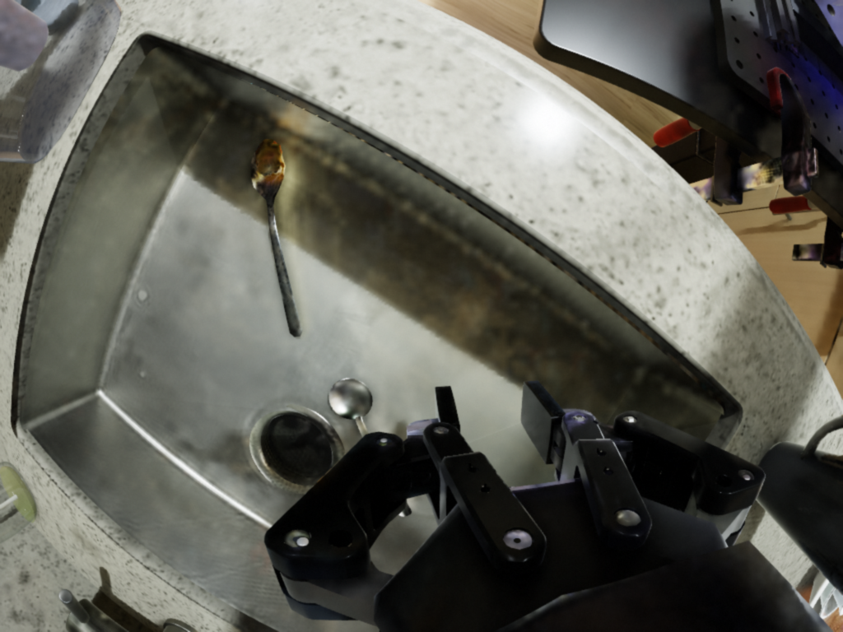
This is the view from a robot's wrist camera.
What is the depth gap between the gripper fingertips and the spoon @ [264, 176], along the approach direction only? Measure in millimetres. 187
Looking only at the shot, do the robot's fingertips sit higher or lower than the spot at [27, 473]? higher
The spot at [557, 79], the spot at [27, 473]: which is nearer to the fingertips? spot at [557, 79]
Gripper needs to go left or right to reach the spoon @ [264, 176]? left
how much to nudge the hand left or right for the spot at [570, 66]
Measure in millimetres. right 69
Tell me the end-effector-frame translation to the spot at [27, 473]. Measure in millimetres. left 428, down 127 and forward 29
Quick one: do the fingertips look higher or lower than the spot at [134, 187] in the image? lower
